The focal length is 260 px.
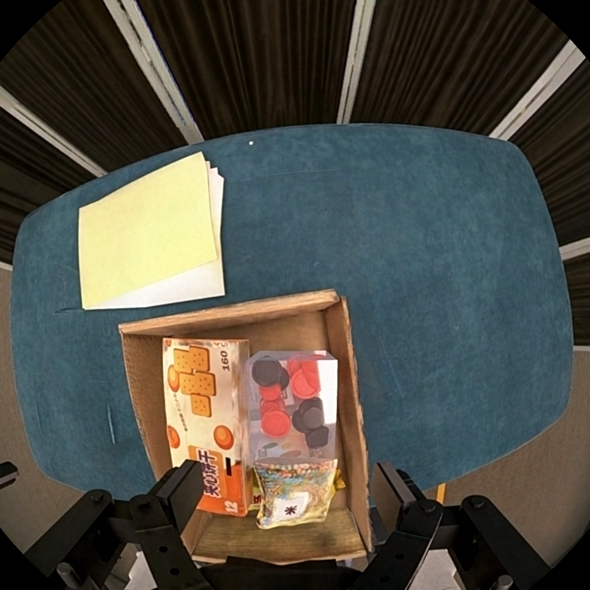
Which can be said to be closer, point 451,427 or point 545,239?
point 451,427

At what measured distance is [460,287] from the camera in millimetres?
378

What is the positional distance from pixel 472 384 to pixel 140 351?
518mm

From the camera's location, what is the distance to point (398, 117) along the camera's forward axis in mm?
653

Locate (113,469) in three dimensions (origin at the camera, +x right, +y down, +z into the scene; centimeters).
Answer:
(-35.8, 34.3, 33.8)

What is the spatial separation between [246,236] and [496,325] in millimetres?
464

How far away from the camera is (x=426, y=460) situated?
34.4 cm

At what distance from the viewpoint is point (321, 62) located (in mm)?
506

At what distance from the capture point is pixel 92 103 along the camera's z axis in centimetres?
37.8

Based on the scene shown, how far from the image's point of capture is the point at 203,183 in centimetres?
38.5

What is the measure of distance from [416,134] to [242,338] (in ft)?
1.66

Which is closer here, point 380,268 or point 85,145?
point 380,268

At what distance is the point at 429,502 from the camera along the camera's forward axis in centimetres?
6.2

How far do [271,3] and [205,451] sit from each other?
0.82 meters

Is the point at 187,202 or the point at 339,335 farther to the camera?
the point at 187,202

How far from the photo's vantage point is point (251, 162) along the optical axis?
40.4 cm

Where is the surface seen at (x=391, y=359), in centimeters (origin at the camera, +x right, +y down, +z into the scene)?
(14.5, 9.7, 36.5)
